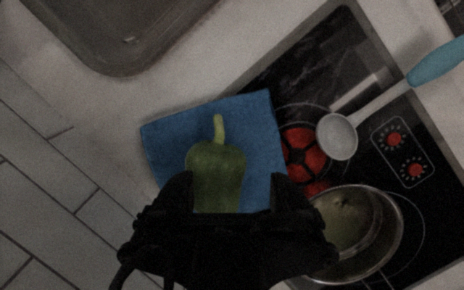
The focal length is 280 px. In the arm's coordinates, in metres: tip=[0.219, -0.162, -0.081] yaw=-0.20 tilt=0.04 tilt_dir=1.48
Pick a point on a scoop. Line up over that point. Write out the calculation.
Scoop: at (334, 140)
Where the gripper would land: (229, 181)
Gap right in the picture ≈ 0.086 m
Gap up in the picture ≈ 0.015 m
Picture right, in the arm's axes = (cos(yaw), sin(yaw)) = (cos(-0.20), sin(-0.20)) = (0.980, -0.199)
Picture up, in the arm's axes = (-sin(yaw), cos(yaw)) = (0.199, 0.980)
Move = gap right · picture right + gap up · picture up = 0.086 · (0.980, -0.199) + 0.015 · (0.199, 0.980) = (0.087, -0.002) m
Target = tip + move = (0.219, -0.162) + (0.087, -0.002) = (0.306, -0.164) m
Length of the move = √(0.087² + (-0.002)²) = 0.087 m
Already lined up (within 0.02 m)? 0.087 ≥ 0.02, so no
